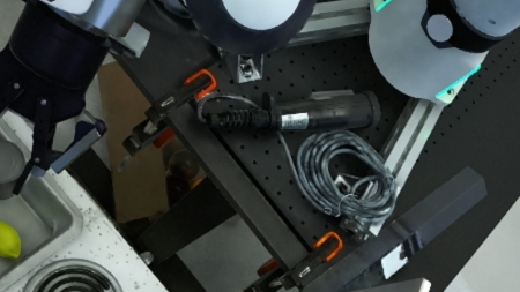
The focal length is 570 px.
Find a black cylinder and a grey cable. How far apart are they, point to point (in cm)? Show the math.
Black cylinder: at (331, 115), depth ~ 76.1 cm
Grey cable: at (369, 208), depth ~ 73.7 cm
Offset across the image ~ 13.2 cm
Depth offset = 76.1 - 73.7 = 2.4 cm
Total distance = sqrt(offset across the image**2 + depth offset**2) = sqrt(13.2**2 + 2.4**2) = 13.4 cm
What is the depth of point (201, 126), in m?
0.733
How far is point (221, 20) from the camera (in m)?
0.402
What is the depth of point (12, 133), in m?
0.766
